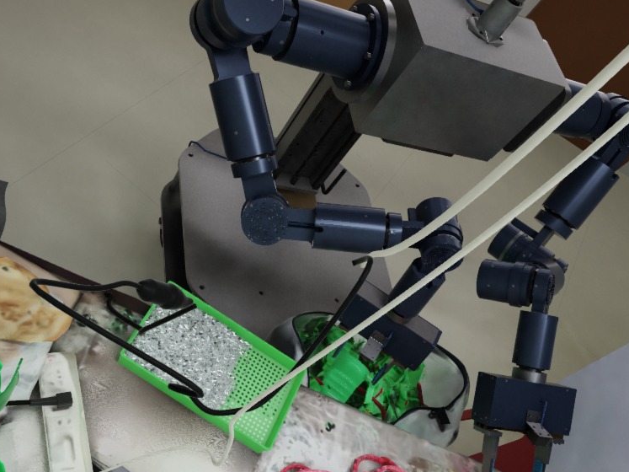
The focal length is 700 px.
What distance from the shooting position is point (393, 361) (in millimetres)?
1190

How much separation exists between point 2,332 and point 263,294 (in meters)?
0.765

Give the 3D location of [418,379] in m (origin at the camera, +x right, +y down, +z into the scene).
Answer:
(0.213, 0.296, 1.450)

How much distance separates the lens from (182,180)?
1610 millimetres

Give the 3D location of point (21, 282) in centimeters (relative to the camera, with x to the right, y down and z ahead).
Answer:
(-37.0, 5.9, 86.5)

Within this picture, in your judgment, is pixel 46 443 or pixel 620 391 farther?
pixel 620 391

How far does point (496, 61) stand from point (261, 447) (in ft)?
2.245

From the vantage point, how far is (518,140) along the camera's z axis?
1.281 meters

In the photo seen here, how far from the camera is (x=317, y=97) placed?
1483 millimetres

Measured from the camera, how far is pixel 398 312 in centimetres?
111.8

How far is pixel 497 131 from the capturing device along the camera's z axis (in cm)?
123.6

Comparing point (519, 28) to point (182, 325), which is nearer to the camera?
point (182, 325)

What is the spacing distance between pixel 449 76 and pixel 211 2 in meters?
0.384

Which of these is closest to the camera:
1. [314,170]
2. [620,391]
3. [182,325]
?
[182,325]

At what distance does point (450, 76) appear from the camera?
1.095m

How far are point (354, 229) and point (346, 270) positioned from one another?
26.02 inches

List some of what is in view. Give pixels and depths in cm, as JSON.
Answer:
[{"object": "white power strip", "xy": [54, 376], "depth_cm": 88.3}, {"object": "flatbread", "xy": [5, 294], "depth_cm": 84.9}]

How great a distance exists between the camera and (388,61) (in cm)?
105.6
